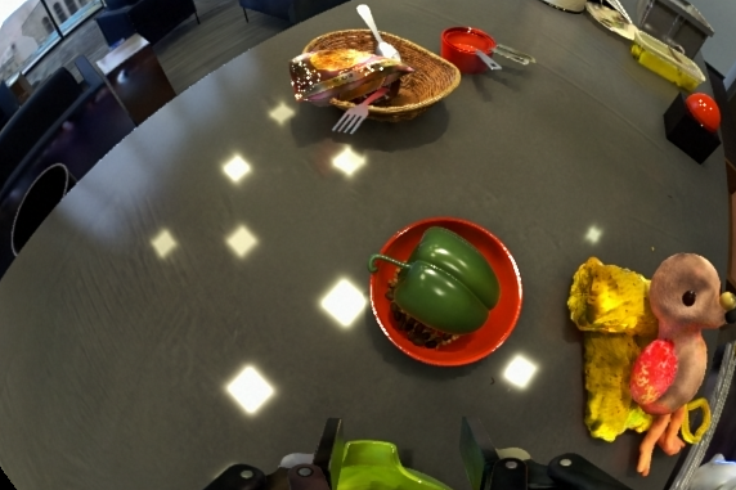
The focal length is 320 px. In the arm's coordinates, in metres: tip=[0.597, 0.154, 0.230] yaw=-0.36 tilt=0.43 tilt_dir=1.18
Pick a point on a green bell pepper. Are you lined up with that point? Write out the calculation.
Green bell pepper: pixel (441, 261)
Spot straight below the gripper: (391, 404)
Offset right in the picture ≈ 0.035 m
Offset up in the picture ≈ 0.108 m
Picture right, in the arm's axes = (cos(yaw), sin(yaw)) = (cos(-0.36), sin(-0.36)) = (0.936, -0.352)
Picture up, in the arm's axes = (-sin(yaw), cos(yaw)) = (0.352, 0.936)
Move = offset right * picture right + offset up * picture up = 0.035 * (0.936, -0.352) + 0.108 * (0.352, 0.936) = (0.071, 0.089) m
Target = tip + move = (0.597, 0.154) + (0.071, 0.089) = (0.668, 0.243) m
Length of the move = sqrt(0.071^2 + 0.089^2) = 0.114 m
Lined up (within 0.02 m)? 0.114 >= 0.02, so no
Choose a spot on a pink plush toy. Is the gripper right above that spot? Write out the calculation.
Pink plush toy: pixel (677, 368)
Spot straight below the gripper: (391, 404)
Offset right in the picture ≈ 0.261 m
Offset up in the picture ≈ -0.011 m, after correcting for the viewing angle (in raw pixels, the point is above the landing spot)
Picture right, in the arm's axes = (cos(yaw), sin(yaw)) = (cos(-0.36), sin(-0.36)) = (0.936, -0.352)
Picture up, in the arm's axes = (-sin(yaw), cos(yaw)) = (0.352, 0.936)
Move = offset right * picture right + offset up * picture up = 0.261 * (0.936, -0.352) + (-0.011) * (0.352, 0.936) = (0.240, -0.102) m
Target = tip + move = (0.597, 0.154) + (0.240, -0.102) = (0.837, 0.052) m
Length of the move = sqrt(0.240^2 + (-0.102)^2) = 0.261 m
Lined up (within 0.02 m)? 0.261 >= 0.02, so no
